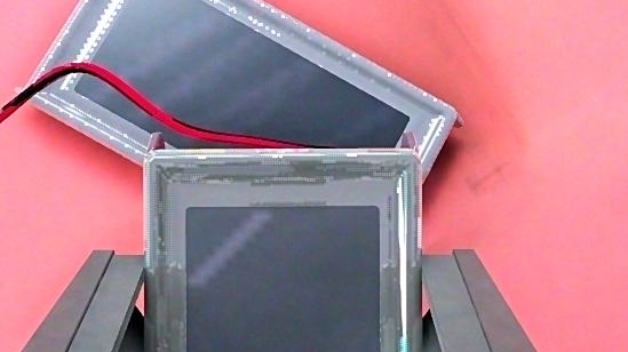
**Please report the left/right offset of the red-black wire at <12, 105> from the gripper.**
6.1 cm to the left.

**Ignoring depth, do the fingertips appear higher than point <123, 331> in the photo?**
Yes.

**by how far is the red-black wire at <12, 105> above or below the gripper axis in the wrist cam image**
3.9 cm up.

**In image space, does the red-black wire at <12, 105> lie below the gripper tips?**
No.

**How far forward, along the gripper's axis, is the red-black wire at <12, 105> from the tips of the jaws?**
Roughly 1.2 cm.

